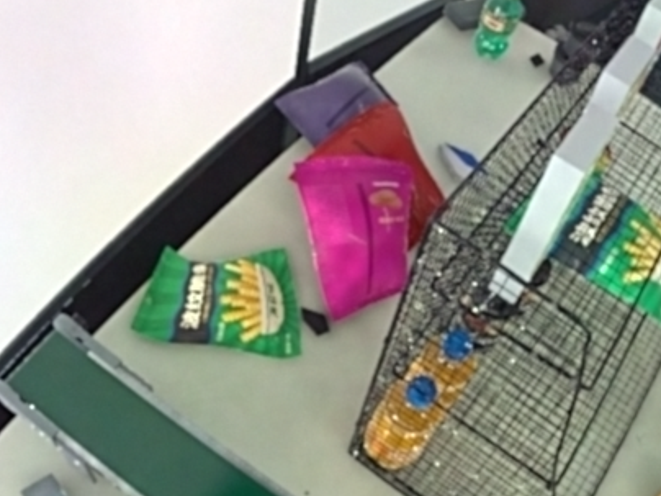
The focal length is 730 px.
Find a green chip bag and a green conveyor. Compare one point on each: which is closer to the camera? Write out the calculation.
Green chip bag: at (251, 313), depth ≈ 84.0 cm
Green conveyor: at (74, 410), depth ≈ 70.4 cm
Comparison: 70.4 < 84.0
Closer: green conveyor
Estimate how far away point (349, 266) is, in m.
0.852
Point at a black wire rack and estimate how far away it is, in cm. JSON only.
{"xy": [540, 357], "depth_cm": 49.0}
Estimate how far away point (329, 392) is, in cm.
83.7
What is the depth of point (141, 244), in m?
1.307
